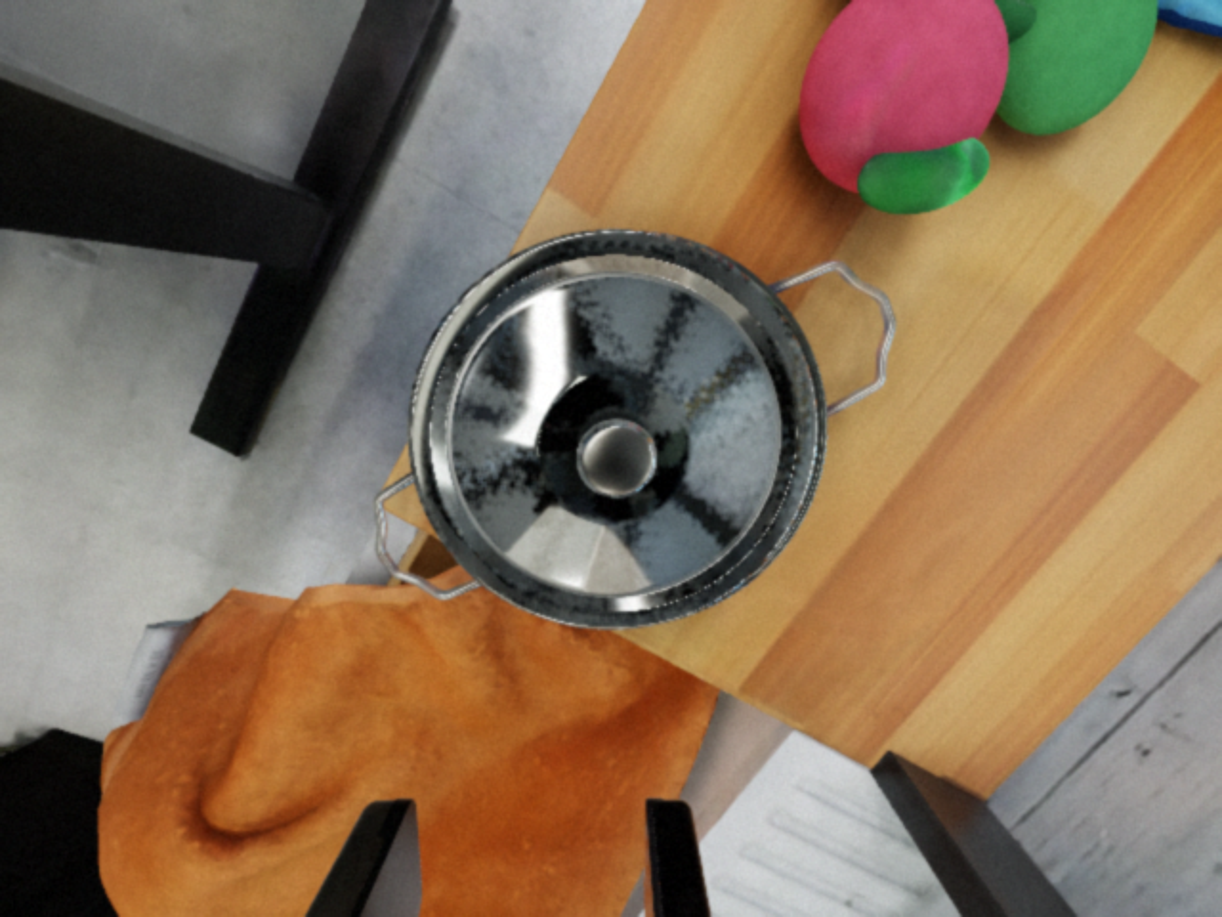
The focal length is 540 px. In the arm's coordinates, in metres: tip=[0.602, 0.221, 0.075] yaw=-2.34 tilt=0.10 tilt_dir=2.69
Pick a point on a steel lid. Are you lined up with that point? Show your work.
Steel lid: at (644, 402)
Going straight down, the gripper lands at: (563, 577)
Error right in the picture ≈ 0.022 m
Error up in the picture ≈ 0.062 m
Picture right, in the arm's axes = (cos(yaw), sin(yaw)) = (cos(-2.34), sin(-2.34)) = (-0.696, -0.718)
Picture up, in the arm's axes = (-sin(yaw), cos(yaw)) = (0.718, -0.696)
Move = error right × picture right + error up × picture up = 0.022 × (-0.696, -0.718) + 0.062 × (0.718, -0.696) = (0.029, -0.059) m
Target = tip + move = (0.602, 0.221) + (0.029, -0.059) = (0.631, 0.162) m
Length of the move = √(0.029² + (-0.059)²) = 0.066 m
Lined up (within 0.02 m)? 0.066 ≥ 0.02, so no
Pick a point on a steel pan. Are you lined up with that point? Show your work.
Steel pan: at (808, 499)
Going straight down, the gripper lands at: (563, 577)
Error right in the picture ≈ 0.064 m
Error up in the picture ≈ 0.037 m
Picture right, in the arm's axes = (cos(yaw), sin(yaw)) = (cos(-2.34), sin(-2.34)) = (-0.696, -0.718)
Picture up, in the arm's axes = (-sin(yaw), cos(yaw)) = (0.718, -0.696)
Move = error right × picture right + error up × picture up = 0.064 × (-0.696, -0.718) + 0.037 × (0.718, -0.696) = (-0.018, -0.072) m
Target = tip + move = (0.602, 0.221) + (-0.018, -0.072) = (0.584, 0.149) m
Length of the move = √((-0.018)² + (-0.072)²) = 0.074 m
Lined up (within 0.02 m)? 0.074 ≥ 0.02, so no
